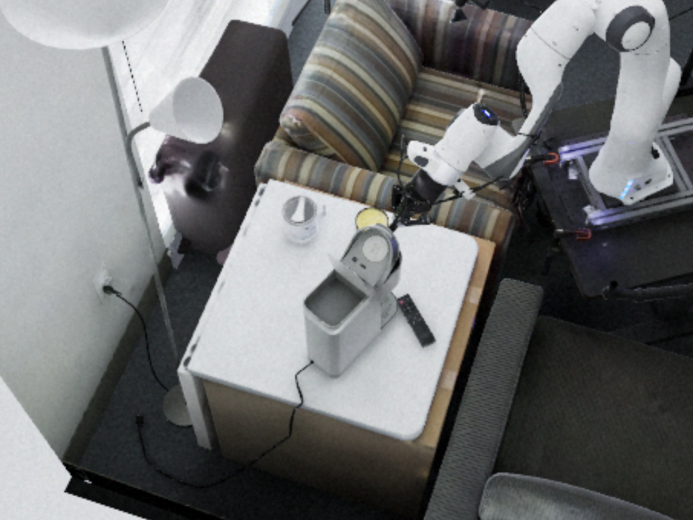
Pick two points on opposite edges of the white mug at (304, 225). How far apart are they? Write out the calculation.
Physical size: about 11.5 cm
Endpoints: (286, 235), (324, 216)
Size in pixels = sqrt((324 - 286)^2 + (235 - 216)^2) = 42 px
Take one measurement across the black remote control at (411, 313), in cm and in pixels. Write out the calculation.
Physical size: about 15.3 cm
Endpoints: (401, 296), (430, 345)
Size in pixels = sqrt((430 - 401)^2 + (345 - 296)^2) = 57 px
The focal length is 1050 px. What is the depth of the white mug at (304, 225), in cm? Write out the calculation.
Distance from the camera = focal length * physical size / size in pixels = 1050 * 11.5 / 42 = 287.5 cm
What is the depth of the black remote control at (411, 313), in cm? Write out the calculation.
Distance from the camera = focal length * physical size / size in pixels = 1050 * 15.3 / 57 = 281.8 cm
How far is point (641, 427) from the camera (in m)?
2.832
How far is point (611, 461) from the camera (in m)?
2.783
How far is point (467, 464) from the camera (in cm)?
257.7
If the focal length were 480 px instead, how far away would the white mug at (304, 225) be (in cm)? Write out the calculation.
Distance from the camera = focal length * physical size / size in pixels = 480 * 11.5 / 42 = 131.4 cm
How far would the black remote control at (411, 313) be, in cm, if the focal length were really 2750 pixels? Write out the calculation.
Distance from the camera = focal length * physical size / size in pixels = 2750 * 15.3 / 57 = 738.2 cm
